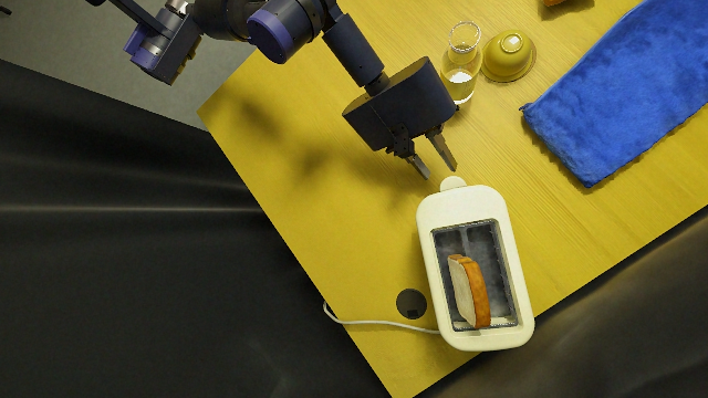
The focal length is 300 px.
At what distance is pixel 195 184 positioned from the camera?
1128 mm

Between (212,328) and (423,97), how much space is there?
27.37 inches

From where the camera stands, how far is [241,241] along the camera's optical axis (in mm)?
1063

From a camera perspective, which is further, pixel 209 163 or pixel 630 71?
pixel 209 163

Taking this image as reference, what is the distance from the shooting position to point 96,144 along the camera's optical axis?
34.66 inches

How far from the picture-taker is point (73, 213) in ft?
2.073

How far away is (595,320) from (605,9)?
0.525 meters

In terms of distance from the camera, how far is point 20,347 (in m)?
0.442

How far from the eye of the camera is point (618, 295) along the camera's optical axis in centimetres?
37.0

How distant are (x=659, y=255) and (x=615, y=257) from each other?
0.349 feet

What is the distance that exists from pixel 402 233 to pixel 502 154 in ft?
0.781

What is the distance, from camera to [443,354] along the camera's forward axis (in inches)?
22.36

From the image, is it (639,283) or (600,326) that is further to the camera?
(639,283)

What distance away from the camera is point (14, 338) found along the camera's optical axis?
443 millimetres

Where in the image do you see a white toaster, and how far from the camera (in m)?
(439, 216), 0.428 m

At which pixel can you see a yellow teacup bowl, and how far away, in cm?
(508, 60), 51.6 cm

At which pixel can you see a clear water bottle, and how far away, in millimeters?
(456, 73), 465 millimeters

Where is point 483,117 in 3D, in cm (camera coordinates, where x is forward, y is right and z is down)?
(57.1, 24.5, -15.3)

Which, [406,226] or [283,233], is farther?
[283,233]

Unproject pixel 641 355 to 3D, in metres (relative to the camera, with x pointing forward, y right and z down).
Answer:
(0.257, 0.243, 0.133)

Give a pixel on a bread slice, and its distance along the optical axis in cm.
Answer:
(471,300), 37.1 cm
